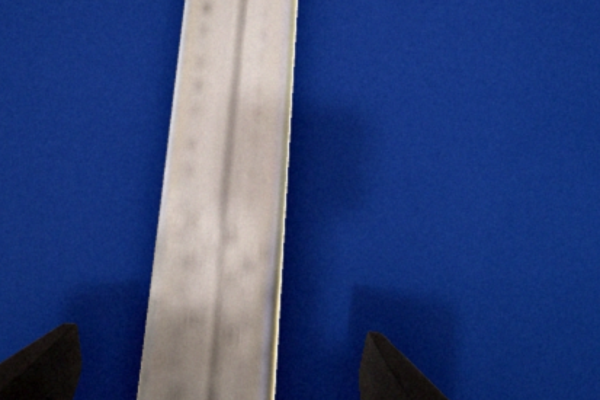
how far forward along the tool axis is the long ruler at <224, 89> relative to the finger tips
[A] 32 mm
[B] 66 mm
Answer: [B]
How far is the long ruler from the tool's pointing line, up or down, in the wrist camera image?
[A] 42 mm up
[B] 42 mm down
Answer: [A]
Which direction and how far sideways to align the fingertips with the surface at <578, 362>?
[A] 104 mm to the right
[B] 104 mm to the left
Answer: [A]
